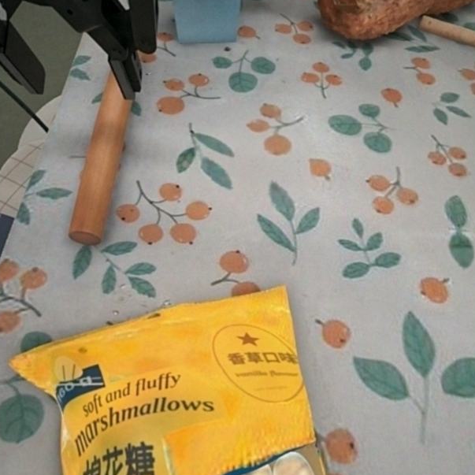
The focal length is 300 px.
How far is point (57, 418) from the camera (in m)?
0.20
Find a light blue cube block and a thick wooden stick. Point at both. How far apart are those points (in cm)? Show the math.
Light blue cube block: at (212, 5), depth ~ 32.8 cm
Thick wooden stick: at (99, 154), depth ~ 25.6 cm
Offset in the image plane ~ 21.4 cm
Depth offset = 32.8 - 25.6 = 7.2 cm
Straight-line distance = sqrt(offset in the image plane**2 + depth offset**2) = sqrt(21.4**2 + 7.2**2) = 22.6 cm
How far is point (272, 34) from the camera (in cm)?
37.8
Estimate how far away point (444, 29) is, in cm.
39.1
